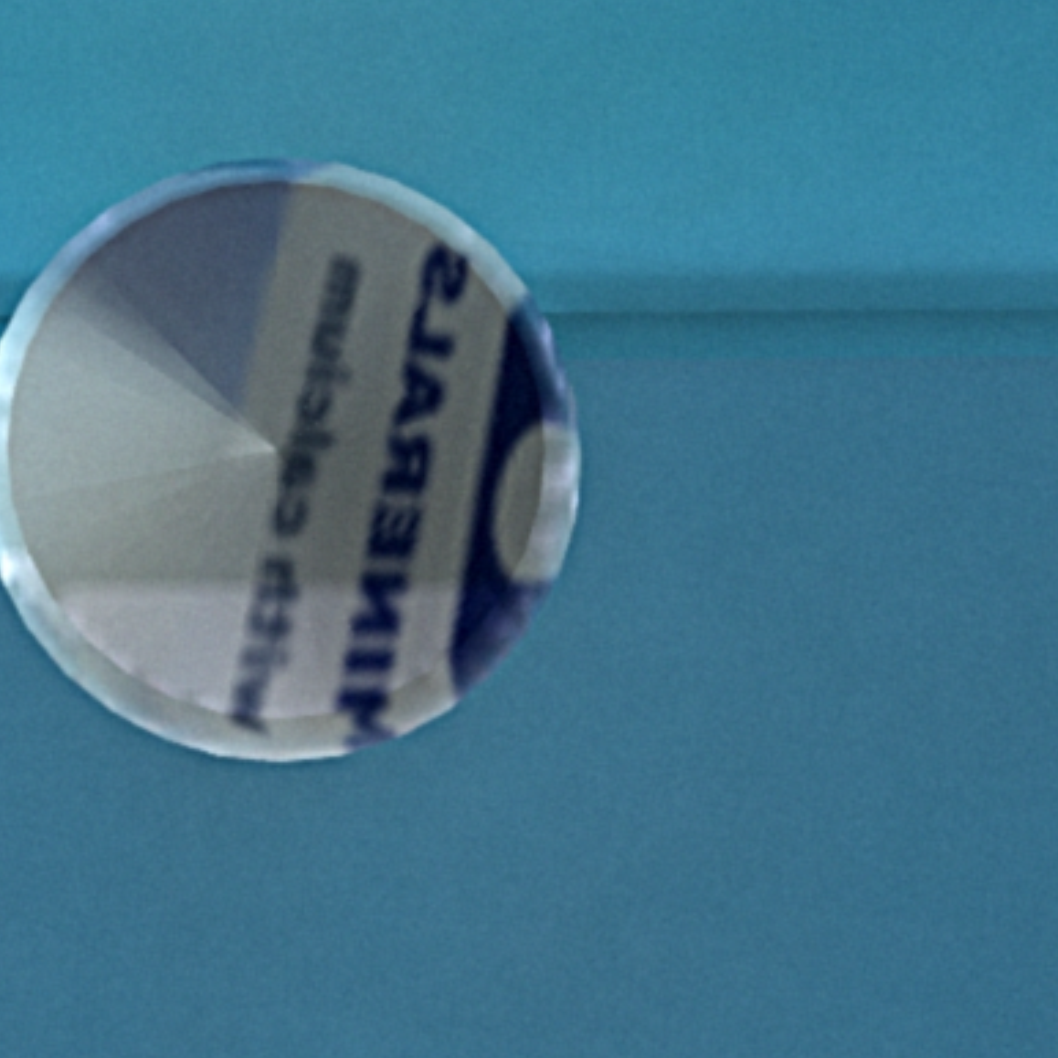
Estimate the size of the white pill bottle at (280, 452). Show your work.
Real span ≈ 4.1 cm
Edge pixels: (143, 728), (412, 189)
Apparent span = √((412 − 143)² + (728 − 189)²) = 602 px
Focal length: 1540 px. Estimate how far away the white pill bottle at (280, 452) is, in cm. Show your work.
Depth = focal length × real span ÷ apparent span = 1540 × 4.1 ÷ 602 = 10.5 cm
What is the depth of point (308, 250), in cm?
10.3
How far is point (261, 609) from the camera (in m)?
0.103
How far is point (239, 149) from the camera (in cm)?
15.5
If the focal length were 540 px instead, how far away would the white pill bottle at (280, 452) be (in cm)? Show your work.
Depth = focal length × real span ÷ apparent span = 540 × 4.1 ÷ 602 = 3.7 cm
